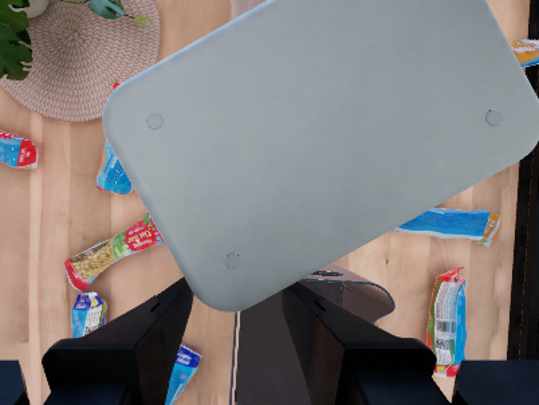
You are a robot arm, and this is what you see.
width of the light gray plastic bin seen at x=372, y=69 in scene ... 11.6 cm
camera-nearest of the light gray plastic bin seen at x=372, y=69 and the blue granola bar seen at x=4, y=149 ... the light gray plastic bin
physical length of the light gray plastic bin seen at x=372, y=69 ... 17.6 cm
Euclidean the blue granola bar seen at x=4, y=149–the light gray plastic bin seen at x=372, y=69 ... 34.5 cm
